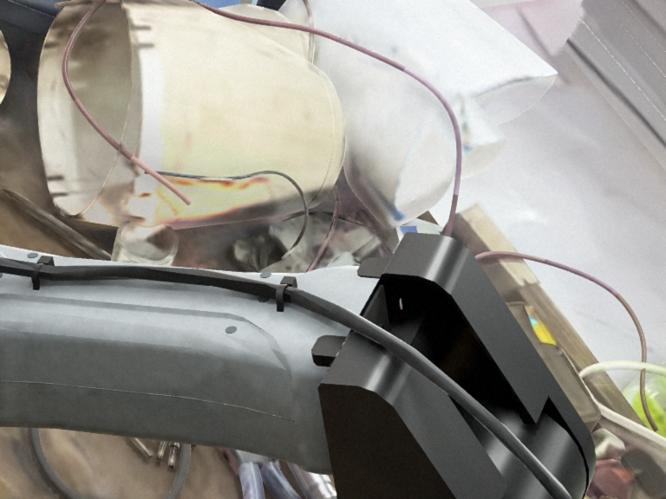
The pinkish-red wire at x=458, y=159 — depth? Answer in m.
1.577 m, roughly.
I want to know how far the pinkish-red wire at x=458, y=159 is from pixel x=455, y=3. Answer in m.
Estimated: 0.113 m.
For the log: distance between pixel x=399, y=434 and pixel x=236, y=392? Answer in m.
I'd say 0.070 m.
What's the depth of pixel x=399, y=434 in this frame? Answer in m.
Looks like 0.887 m.
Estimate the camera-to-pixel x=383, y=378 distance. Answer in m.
Maybe 0.886 m.
